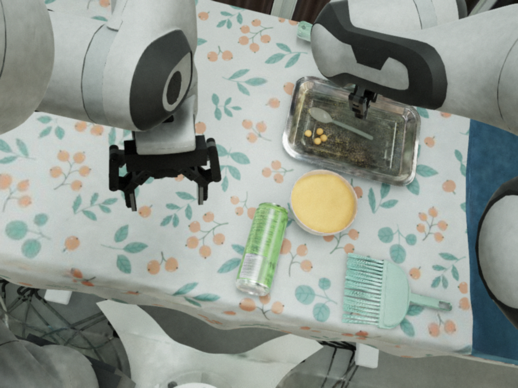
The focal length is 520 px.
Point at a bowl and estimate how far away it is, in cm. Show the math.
Pixel: (327, 210)
Endpoints: (289, 202), (358, 202)
Size in the image = 358 - 289 = 69 px
Real size ≈ 11.8 cm
Distance = focal length · real size / size in the image = 520 · 11.8 / 69 = 88.9 cm
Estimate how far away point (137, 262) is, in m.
0.84
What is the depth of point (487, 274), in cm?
32.3
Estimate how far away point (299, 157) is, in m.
0.94
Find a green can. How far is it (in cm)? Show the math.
Pixel: (262, 257)
Endpoints: (250, 294), (275, 203)
Size in the image = √((275 - 250)² + (294 - 203)²) = 94 px
Real size ≈ 15.3 cm
Distance = focal length · real size / size in the image = 520 · 15.3 / 94 = 84.6 cm
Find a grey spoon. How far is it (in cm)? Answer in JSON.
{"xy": [315, 113], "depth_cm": 100.2}
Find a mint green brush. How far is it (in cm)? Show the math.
Pixel: (393, 290)
Endpoints: (344, 287), (452, 304)
Size in the image = √((452 - 344)² + (304 - 287)²) = 109 px
Real size ≈ 19.1 cm
Distance = focal length · real size / size in the image = 520 · 19.1 / 109 = 91.1 cm
